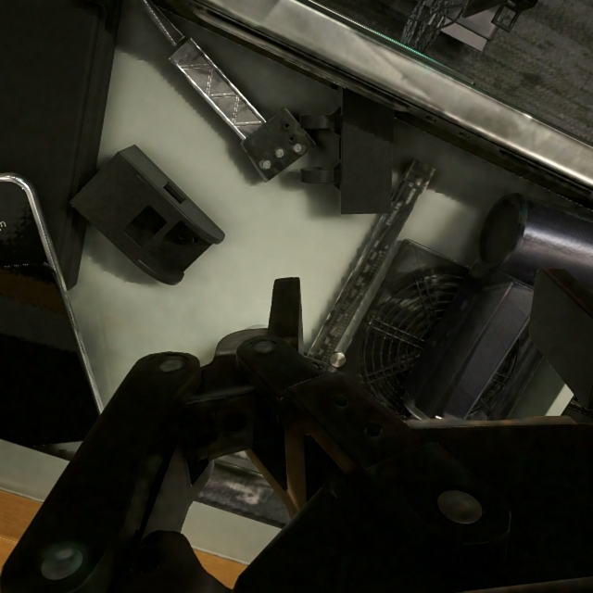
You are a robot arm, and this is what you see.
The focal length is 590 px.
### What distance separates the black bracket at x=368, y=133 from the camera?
The depth is 353 mm.

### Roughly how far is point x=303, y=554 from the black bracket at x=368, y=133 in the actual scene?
~311 mm

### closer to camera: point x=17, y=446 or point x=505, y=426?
The closer one is point x=505, y=426.

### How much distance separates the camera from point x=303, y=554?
It's roughly 75 mm from the lens.

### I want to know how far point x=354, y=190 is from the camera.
Roughly 364 mm from the viewpoint.

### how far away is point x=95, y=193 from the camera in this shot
It's roughly 342 mm from the lens.

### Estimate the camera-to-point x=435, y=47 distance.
Somewhere near 1107 mm.

